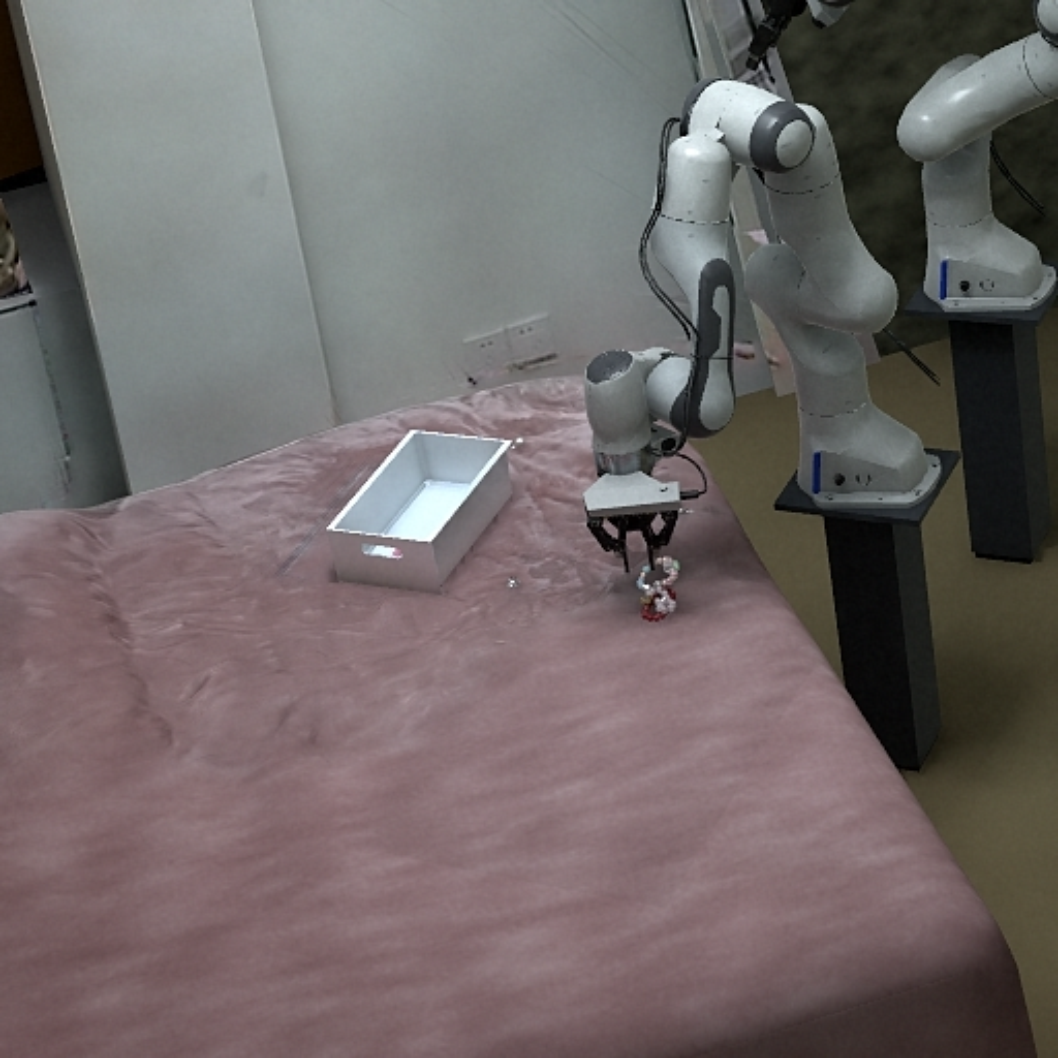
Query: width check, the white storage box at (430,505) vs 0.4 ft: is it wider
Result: yes
